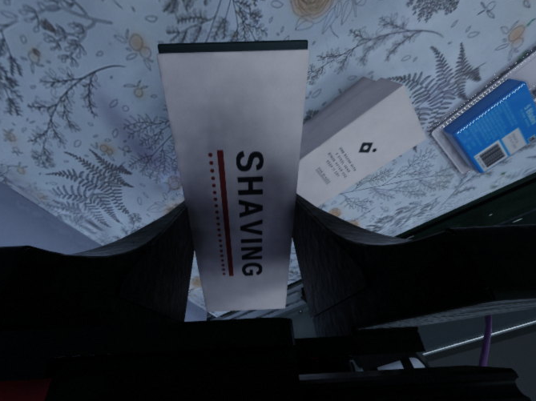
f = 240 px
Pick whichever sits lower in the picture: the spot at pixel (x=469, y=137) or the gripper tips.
In the picture, the gripper tips appear lower than the spot at pixel (x=469, y=137).

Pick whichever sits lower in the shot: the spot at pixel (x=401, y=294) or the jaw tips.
In the shot, the spot at pixel (x=401, y=294) appears lower than the jaw tips.

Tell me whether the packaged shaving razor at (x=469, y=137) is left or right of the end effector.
Right, no doubt.

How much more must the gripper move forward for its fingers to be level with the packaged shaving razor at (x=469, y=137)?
About 9.8 cm.

